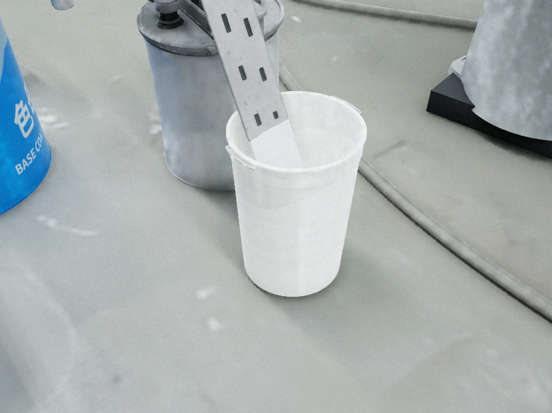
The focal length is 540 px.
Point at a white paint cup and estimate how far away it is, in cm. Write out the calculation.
Location: (295, 257)
Opposite edges: (263, 289), (304, 91)
Size in pixels = √((304 - 263)² + (289 - 91)²) = 202 px
Physical size ≈ 14.0 cm
Distance = focal length · physical size / size in pixels = 540 · 14.0 / 202 = 37.4 cm
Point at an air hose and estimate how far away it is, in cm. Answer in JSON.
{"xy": [467, 253], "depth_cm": 41.2}
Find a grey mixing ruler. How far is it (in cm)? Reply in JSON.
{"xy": [234, 16], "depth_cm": 33.2}
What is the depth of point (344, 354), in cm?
36.6
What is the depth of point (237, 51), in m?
0.338
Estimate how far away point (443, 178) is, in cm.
48.5
